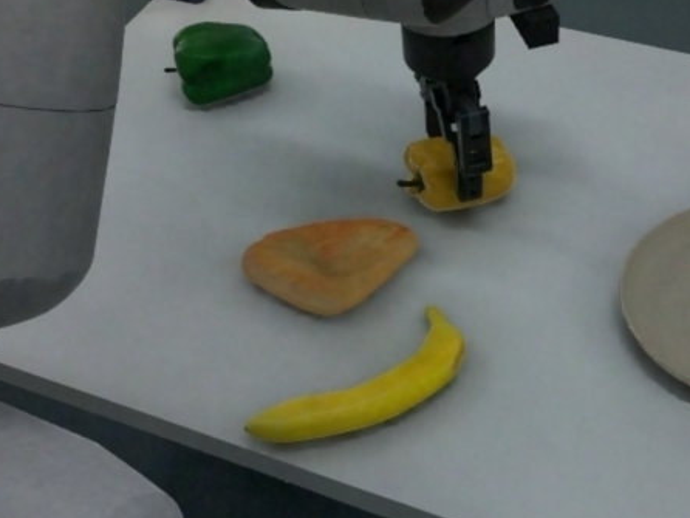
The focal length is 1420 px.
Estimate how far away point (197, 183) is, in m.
1.296
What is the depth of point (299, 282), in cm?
115.5
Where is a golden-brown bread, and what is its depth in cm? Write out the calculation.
Position in the image: (319, 263)
Edge pixels: (244, 273), (405, 262)
Apparent size = sqrt((405 - 244)**2 + (273 - 262)**2) = 161 px
Actual size ~ 13.4 cm
Distance = focal length * actual size / apparent size = 1420 * 13.4 / 161 = 118.2 cm
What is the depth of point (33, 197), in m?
0.555
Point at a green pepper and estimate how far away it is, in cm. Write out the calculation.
Position in the image: (232, 61)
Edge pixels: (171, 72), (267, 46)
Apparent size = sqrt((267 - 171)**2 + (72 - 46)**2) = 99 px
Actual size ~ 9.8 cm
Distance = focal length * actual size / apparent size = 1420 * 9.8 / 99 = 140.6 cm
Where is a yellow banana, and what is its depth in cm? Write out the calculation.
Position in the image: (424, 364)
Edge pixels: (284, 442), (459, 332)
Apparent size = sqrt((459 - 284)**2 + (442 - 332)**2) = 207 px
Actual size ~ 16.4 cm
Distance = focal length * actual size / apparent size = 1420 * 16.4 / 207 = 112.5 cm
